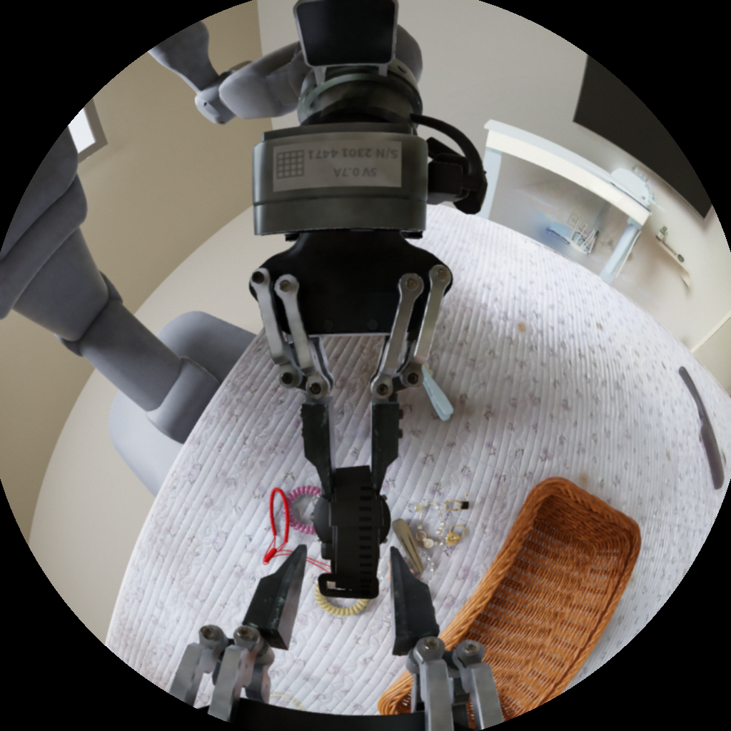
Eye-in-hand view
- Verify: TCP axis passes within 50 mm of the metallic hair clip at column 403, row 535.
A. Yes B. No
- B
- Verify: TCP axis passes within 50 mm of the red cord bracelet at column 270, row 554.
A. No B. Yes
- A
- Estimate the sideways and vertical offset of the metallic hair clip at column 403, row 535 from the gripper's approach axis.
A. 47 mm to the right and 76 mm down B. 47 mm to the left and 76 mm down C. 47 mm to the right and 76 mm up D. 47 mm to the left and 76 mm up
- A
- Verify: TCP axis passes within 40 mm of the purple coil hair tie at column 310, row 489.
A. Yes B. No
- B
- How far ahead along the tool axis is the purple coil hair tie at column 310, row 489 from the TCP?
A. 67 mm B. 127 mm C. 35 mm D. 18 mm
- B
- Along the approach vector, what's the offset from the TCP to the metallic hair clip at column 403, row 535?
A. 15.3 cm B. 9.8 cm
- B
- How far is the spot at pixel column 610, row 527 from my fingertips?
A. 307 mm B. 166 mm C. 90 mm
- A
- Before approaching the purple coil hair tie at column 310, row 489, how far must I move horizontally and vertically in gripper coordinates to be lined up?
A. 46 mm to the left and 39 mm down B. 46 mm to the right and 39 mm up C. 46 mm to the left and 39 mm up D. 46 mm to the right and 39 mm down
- A
